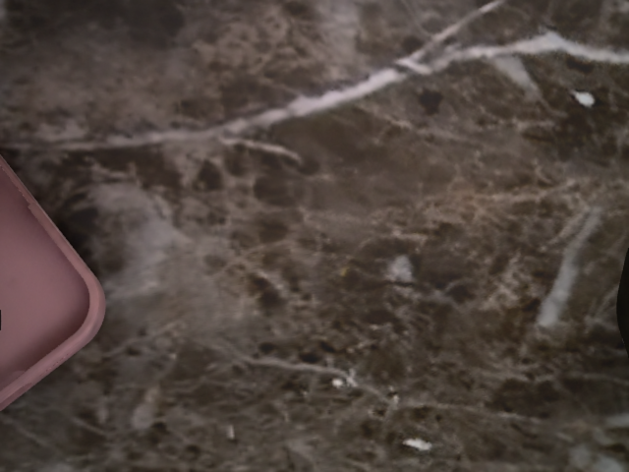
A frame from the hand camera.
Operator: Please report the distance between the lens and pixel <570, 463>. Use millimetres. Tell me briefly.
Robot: Close to 205 mm.
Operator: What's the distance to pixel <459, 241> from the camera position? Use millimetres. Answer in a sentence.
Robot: It's roughly 221 mm from the lens.
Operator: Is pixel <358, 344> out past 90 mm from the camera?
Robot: yep
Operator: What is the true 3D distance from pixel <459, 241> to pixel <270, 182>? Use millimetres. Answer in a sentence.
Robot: The distance is about 60 mm.
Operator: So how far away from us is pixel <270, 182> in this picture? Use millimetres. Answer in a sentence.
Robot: I'd estimate 223 mm.
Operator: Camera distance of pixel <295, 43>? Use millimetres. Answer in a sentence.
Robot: It's 236 mm away.
